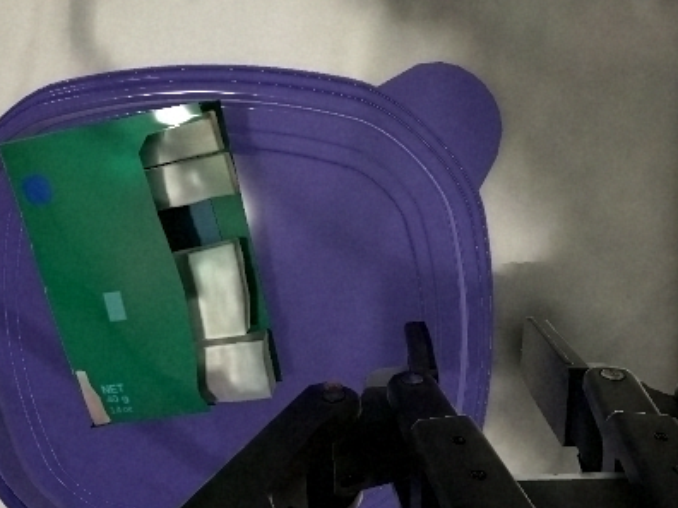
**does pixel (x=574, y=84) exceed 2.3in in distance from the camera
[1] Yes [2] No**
1

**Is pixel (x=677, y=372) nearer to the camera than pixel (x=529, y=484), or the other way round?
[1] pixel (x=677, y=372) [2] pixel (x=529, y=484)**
2

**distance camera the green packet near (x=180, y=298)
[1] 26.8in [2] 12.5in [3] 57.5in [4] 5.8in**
4

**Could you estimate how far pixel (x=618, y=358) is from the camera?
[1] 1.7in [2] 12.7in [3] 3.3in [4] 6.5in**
4

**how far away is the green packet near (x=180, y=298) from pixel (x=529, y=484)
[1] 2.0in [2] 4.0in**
2

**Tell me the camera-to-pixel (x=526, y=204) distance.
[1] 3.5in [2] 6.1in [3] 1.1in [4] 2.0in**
2

